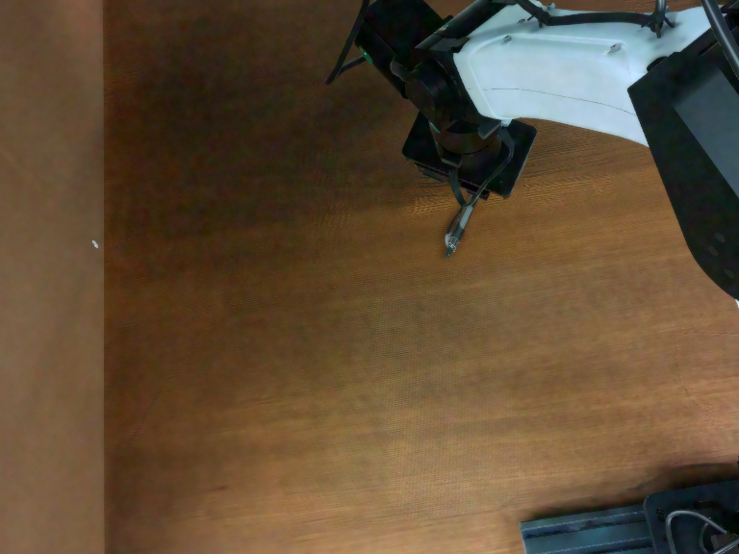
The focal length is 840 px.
Question: Find the depth of the pen near x=468, y=213. (in cm) Number only.
Answer: 81.4

Question: Judging from the image, how far is the point at x=122, y=21 from the pen near x=468, y=213? (in cm) Number only.
Answer: 46.2

Question: Is it more than 40 cm from the camera to the point at x=369, y=259? Reply YES or NO.
Answer: YES

Question: Camera distance of the point at x=571, y=69? (in cm) Number only.
Answer: 43.7

Question: How far into the scene is the point at x=513, y=311, counting from the camera? (in cm) Number only.
Answer: 78.2

